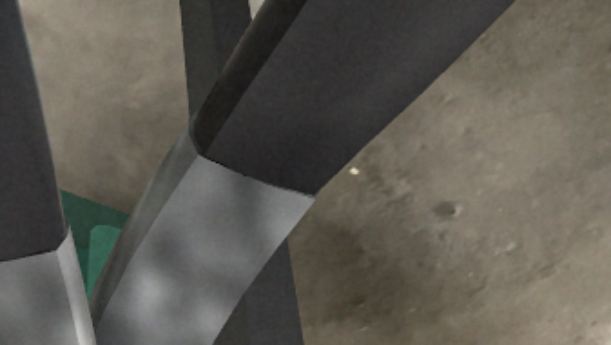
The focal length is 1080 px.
### How do the surface at (96,216) and the surface at (443,53) compare, which is closer to the camera? Use a full sentence.
For the surface at (96,216) versus the surface at (443,53), closer to the camera is the surface at (443,53).

### Distance from the surface at (443,53) to the surface at (214,48)? I need it in cm. Use a full sentence.
The distance of the surface at (214,48) from the surface at (443,53) is about 77.4 cm.

### Range to the surface at (242,226)? I need it in cm. Use a full sentence.
The distance between the camera and the surface at (242,226) comes out to 7.9 cm.

